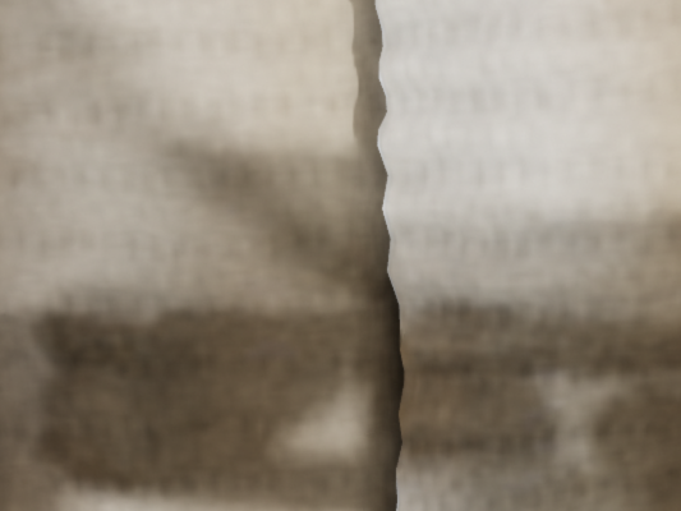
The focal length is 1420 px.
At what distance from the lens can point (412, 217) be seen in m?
0.127

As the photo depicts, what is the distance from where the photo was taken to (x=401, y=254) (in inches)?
5.11

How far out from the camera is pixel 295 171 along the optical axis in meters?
0.135

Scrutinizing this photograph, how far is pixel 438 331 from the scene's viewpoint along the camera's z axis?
0.129 metres

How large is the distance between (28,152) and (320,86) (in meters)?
0.029

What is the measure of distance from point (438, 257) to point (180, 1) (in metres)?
0.034

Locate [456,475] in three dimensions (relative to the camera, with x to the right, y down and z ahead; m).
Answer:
(0.011, 0.020, 0.131)

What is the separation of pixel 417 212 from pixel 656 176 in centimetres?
2.2

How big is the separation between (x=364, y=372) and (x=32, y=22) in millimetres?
46

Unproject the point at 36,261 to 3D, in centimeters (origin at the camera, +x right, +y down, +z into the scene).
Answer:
(-3.0, 0.1, 14.1)

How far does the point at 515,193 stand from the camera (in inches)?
4.73

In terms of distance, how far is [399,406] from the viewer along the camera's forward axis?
141 millimetres

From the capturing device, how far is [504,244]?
0.403 ft

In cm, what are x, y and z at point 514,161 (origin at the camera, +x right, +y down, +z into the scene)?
(1.5, -0.8, 11.9)

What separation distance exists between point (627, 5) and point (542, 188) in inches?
0.67

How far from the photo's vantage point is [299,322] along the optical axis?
0.456 ft

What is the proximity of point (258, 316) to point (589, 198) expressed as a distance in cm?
3.7

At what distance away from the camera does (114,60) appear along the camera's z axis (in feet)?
0.444
